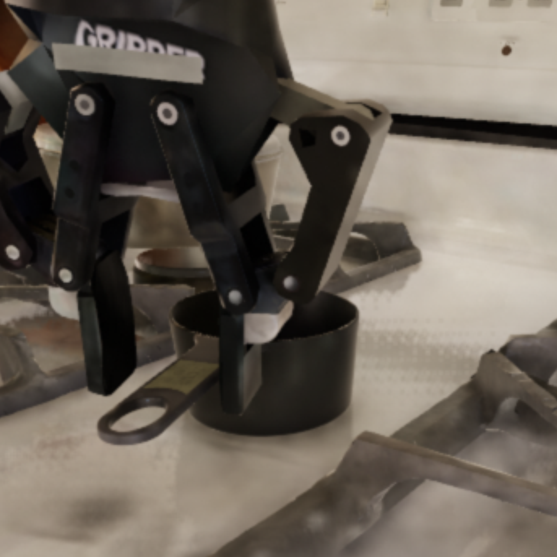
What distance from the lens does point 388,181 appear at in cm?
69.2

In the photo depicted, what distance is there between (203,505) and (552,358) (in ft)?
0.572

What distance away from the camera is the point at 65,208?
0.258 m

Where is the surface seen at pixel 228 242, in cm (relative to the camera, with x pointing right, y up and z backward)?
(-1.4, 1.1, -24.9)

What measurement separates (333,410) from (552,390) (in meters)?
0.098

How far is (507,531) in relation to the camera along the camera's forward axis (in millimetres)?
313

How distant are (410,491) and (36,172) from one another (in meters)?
0.169

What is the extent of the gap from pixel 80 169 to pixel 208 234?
42 millimetres

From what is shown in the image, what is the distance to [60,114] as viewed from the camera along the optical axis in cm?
25.6

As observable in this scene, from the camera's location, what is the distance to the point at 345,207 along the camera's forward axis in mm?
232

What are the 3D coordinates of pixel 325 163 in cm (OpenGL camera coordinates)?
(1.3, 3.2, -22.9)

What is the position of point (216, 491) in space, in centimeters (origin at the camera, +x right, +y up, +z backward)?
(-2.0, -7.2, -29.0)

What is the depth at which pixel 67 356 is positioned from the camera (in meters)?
0.504

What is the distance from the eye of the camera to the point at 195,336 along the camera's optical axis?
1.057 ft

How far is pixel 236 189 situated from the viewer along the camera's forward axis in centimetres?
26.7

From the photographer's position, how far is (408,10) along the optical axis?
2.049 feet
